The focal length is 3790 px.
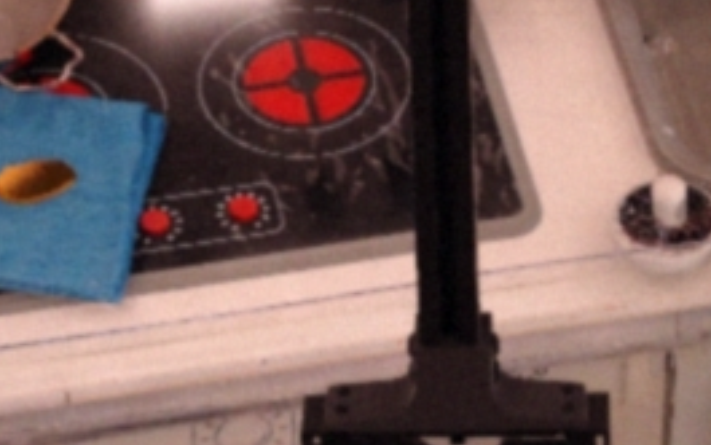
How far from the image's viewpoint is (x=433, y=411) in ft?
4.159

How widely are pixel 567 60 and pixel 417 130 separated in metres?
0.418

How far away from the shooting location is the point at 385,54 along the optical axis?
163.1 cm

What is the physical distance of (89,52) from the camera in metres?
1.637

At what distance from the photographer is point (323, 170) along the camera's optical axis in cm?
158.4

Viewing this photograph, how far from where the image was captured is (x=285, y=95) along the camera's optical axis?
161.5cm

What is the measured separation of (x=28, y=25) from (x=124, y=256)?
0.147 meters

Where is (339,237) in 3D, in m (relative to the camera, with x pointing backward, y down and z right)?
(-1.557, 0.006, -0.007)

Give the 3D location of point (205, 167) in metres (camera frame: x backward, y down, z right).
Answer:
(-1.587, -0.023, -0.063)

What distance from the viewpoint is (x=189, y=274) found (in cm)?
154.4

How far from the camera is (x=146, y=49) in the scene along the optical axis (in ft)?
5.370

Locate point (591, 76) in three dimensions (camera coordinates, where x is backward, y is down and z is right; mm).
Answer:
(-1624, -62, 101)

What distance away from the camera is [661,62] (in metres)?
1.717

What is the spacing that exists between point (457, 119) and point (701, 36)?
525 millimetres

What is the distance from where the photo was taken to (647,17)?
1720 mm
